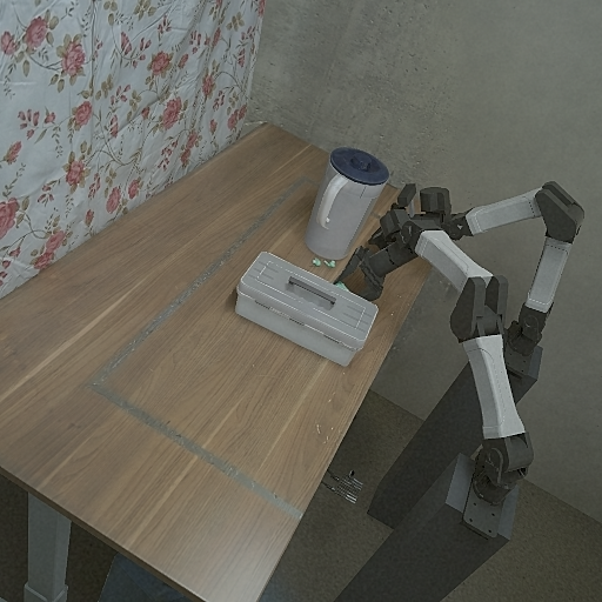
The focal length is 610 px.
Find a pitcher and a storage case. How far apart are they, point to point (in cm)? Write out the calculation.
Pitcher: pixel (347, 218), depth ≈ 155.4 cm
Storage case: pixel (313, 302), depth ≈ 136.9 cm
Offset in the image plane ≈ 23.3 cm
Depth offset = 155.4 - 136.9 = 18.5 cm
Distance = sqrt(offset in the image plane^2 + depth offset^2) = sqrt(23.3^2 + 18.5^2) = 29.8 cm
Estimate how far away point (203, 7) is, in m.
1.468
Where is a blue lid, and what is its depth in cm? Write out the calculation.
Pixel: (360, 167)
Edge pixels: (331, 152), (386, 180)
Apparent size = sqrt((386 - 331)^2 + (180 - 152)^2) = 62 px
Physical size ≈ 15.4 cm
Depth = focal length * physical size / apparent size = 610 * 15.4 / 62 = 151.5 cm
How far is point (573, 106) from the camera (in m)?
1.717
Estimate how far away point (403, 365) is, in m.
2.441
